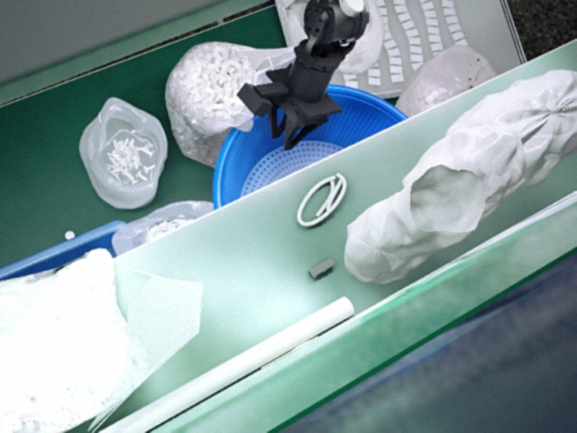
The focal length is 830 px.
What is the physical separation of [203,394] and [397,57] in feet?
2.932

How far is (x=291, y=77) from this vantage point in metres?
1.150

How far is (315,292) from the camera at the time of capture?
1080 millimetres

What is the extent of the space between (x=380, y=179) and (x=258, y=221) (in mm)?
187

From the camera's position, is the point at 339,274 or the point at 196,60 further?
the point at 196,60

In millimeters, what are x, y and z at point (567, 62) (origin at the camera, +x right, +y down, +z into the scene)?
(429, -236, 1282)

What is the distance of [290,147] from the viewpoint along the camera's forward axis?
4.044 ft

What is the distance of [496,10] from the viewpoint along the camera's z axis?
5.664 ft

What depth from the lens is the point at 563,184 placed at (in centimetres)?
122.1

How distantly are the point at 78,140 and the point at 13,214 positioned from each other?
172mm

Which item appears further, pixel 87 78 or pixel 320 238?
pixel 87 78

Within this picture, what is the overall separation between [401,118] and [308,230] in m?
0.445

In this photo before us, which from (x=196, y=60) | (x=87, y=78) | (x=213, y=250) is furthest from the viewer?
(x=87, y=78)

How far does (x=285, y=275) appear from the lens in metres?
1.076

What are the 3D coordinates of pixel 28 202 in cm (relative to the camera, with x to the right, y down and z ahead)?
(-43.9, -2.4, 140.9)

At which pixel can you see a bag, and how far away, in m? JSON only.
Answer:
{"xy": [404, 245], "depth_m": 0.943}

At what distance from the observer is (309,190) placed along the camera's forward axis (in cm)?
111.7

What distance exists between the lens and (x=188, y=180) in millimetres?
1492
